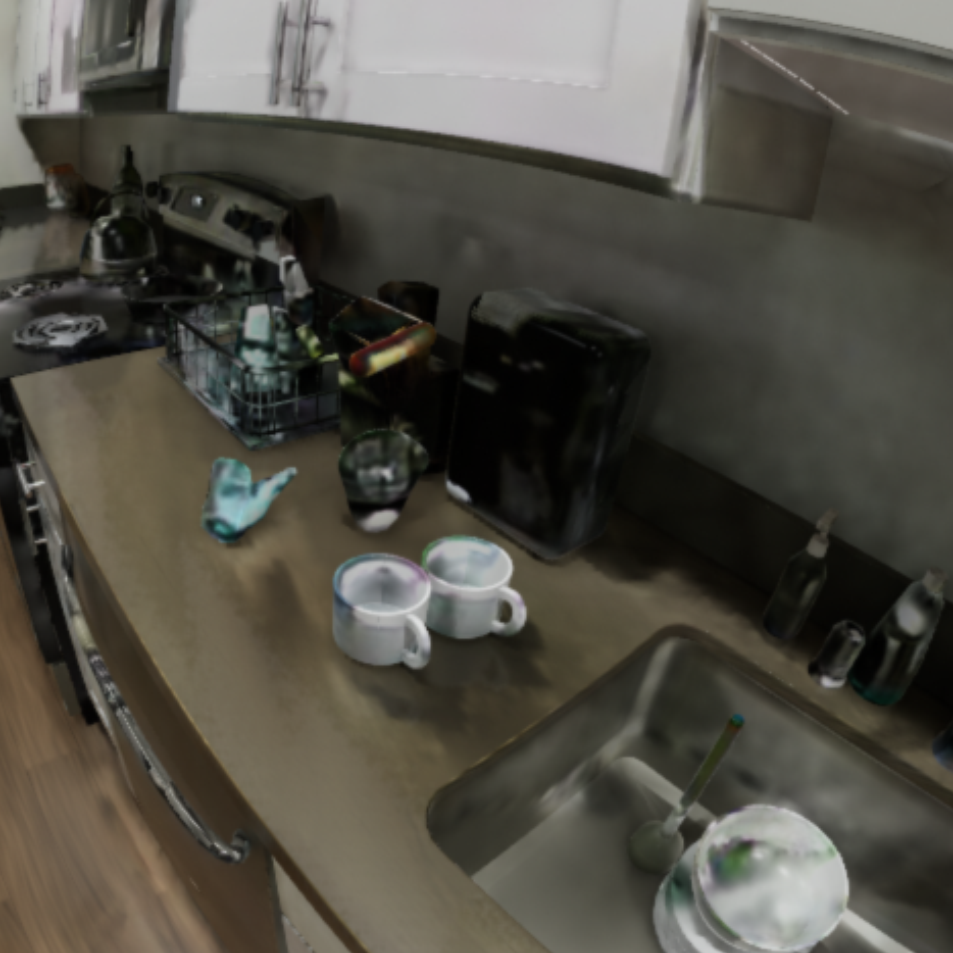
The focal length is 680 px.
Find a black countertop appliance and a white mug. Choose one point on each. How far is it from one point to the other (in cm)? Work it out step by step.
Black countertop appliance: at (560, 362), depth ≈ 67.8 cm
White mug: at (392, 588), depth ≈ 66.0 cm
Gap across the image ≈ 28.0 cm
Depth gap = 67.8 − 66.0 = 1.8 cm
Total distance = √(gap across the image² + depth gap²) = √(28.0² + 1.8²) = 28.1 cm
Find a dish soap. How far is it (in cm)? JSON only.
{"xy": [876, 678], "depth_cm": 59.5}
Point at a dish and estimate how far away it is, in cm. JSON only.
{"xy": [766, 898], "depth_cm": 56.2}
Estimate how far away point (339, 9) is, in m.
0.63
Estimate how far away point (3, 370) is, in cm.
105.3
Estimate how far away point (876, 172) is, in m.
0.57
